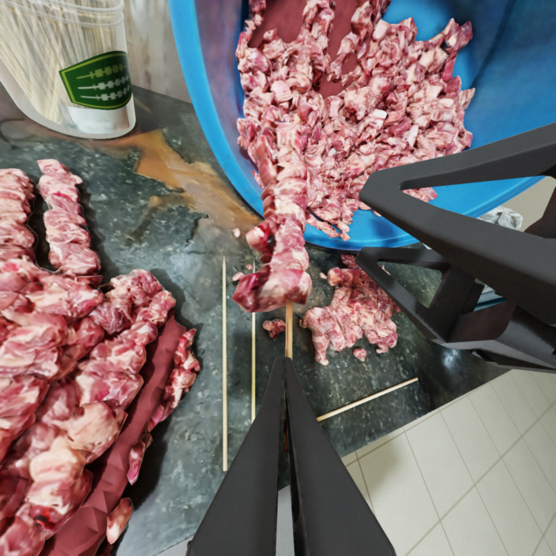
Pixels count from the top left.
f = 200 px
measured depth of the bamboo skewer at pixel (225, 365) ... 23 centimeters
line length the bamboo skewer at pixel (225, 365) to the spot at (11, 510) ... 15 centimeters
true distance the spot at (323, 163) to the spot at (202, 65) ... 25 centimeters
